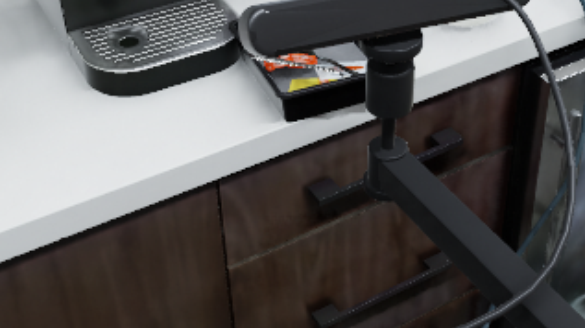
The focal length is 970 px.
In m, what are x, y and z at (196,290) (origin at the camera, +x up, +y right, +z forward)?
(-0.154, -0.116, 1.201)

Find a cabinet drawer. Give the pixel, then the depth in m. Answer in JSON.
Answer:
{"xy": [270, 290], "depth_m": 1.267}

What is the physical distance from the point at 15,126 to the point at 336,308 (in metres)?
0.510

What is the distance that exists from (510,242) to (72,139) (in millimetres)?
724

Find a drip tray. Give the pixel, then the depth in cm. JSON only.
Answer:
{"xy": [161, 50], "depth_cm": 116.2}

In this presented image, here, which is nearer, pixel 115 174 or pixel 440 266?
pixel 115 174

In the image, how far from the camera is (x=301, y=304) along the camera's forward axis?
1318mm

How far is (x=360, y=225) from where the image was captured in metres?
1.286

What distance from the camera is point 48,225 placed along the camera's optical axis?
101.8 cm

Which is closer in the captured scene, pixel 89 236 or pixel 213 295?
pixel 89 236

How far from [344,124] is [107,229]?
0.979 feet

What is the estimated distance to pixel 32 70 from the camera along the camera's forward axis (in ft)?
3.960

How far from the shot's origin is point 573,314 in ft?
1.678

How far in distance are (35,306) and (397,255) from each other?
512 millimetres

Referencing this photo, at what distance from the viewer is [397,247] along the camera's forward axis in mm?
1356

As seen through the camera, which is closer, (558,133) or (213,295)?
(213,295)

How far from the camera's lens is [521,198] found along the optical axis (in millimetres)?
1412

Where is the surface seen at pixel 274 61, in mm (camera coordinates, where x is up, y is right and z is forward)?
(119, -21, 1120)

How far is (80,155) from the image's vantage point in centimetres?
107.8
